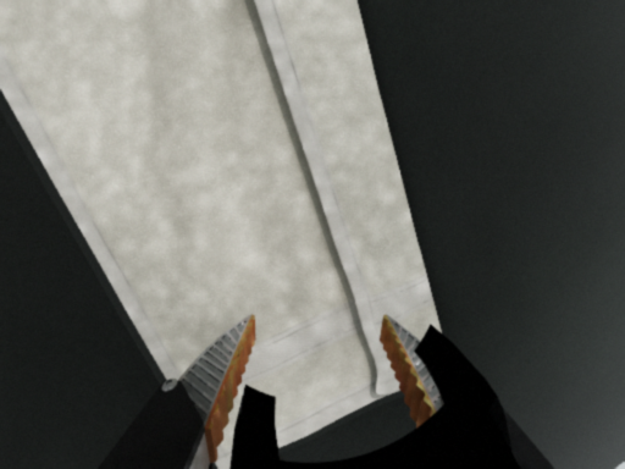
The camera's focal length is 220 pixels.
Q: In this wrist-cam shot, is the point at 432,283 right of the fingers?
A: Yes
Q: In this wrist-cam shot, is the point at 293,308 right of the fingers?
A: No
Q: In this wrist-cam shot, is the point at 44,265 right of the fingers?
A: No
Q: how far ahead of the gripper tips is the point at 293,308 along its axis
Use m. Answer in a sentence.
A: In the pointing direction, the distance still to close between the jaws and the point at 293,308 is 0.046 m.
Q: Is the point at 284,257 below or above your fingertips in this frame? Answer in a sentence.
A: In the frame, the point at 284,257 is above the fingertips.
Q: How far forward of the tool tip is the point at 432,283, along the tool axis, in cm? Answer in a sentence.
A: The axial distance from the jaws to the point at 432,283 is 7.1 cm.
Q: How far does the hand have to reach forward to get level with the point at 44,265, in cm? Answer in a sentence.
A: The forward distance from the fingertips along the tool axis to the point at 44,265 is 2.9 cm.
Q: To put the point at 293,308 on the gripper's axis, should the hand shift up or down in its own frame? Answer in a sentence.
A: In the gripper frame, pointing straight at the point at 293,308 requires the gripper to move down.
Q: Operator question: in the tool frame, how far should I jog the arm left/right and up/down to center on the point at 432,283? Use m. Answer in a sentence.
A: To line the gripper up with the point at 432,283 in its own frame, it should move 0.096 m right and 0.011 m down.
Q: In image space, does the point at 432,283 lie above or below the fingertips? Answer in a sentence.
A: In the image, the point at 432,283 is above the fingertips.
